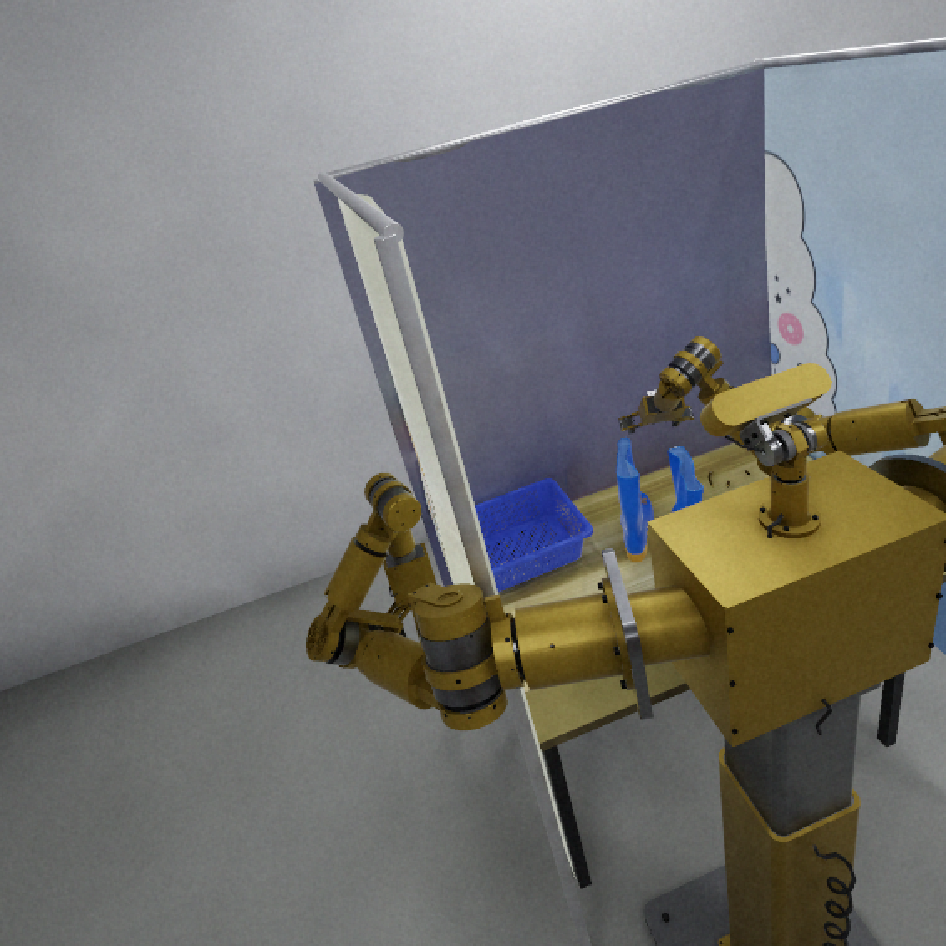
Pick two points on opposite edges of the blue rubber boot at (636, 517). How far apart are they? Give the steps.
True size ≈ 28.6 cm
Edge pixels: (631, 444), (640, 561)
Size in pixels = √((640 − 631)² + (561 − 444)²) = 117 px
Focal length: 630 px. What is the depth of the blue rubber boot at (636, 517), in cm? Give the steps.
Depth = focal length × true size ÷ size in pixels = 630 × 28.6 ÷ 117 = 154.0 cm
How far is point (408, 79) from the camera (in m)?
2.17
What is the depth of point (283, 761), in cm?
208.9
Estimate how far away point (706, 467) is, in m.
1.79
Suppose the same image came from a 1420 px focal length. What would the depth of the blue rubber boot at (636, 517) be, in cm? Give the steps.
Depth = focal length × true size ÷ size in pixels = 1420 × 28.6 ÷ 117 = 347.1 cm
